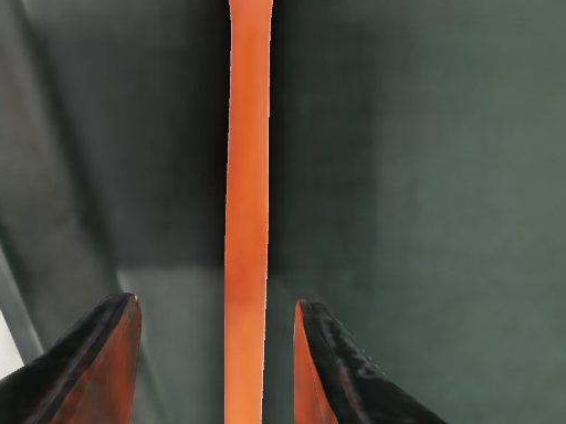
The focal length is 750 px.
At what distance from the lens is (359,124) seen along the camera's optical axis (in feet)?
0.498

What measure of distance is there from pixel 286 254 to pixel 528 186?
0.052 metres

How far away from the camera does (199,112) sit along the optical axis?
14.9 centimetres

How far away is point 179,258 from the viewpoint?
163 mm

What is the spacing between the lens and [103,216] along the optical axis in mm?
158

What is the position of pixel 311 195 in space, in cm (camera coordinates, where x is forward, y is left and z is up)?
(15.8, -0.6, 0.3)

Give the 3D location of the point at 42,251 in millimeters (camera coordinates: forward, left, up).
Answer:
(151, 49, -8)

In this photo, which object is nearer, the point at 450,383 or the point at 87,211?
the point at 87,211

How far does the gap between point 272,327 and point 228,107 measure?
0.053 m

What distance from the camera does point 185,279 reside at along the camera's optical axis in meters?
0.165

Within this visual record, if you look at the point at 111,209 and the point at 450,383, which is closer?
the point at 111,209

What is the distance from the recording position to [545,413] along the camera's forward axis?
0.606 ft

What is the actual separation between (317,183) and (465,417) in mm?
73

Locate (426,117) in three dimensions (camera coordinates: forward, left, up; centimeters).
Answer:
(15.2, -2.8, 1.9)

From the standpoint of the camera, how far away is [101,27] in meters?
0.141

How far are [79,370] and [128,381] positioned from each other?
3.7 centimetres

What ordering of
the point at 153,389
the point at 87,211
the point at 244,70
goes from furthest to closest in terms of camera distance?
1. the point at 153,389
2. the point at 87,211
3. the point at 244,70

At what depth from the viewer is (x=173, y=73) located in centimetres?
14.6

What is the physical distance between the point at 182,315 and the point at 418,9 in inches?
3.22

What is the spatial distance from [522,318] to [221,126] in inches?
3.20

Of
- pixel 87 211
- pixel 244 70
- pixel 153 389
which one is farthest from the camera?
pixel 153 389

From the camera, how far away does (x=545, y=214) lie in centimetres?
16.2
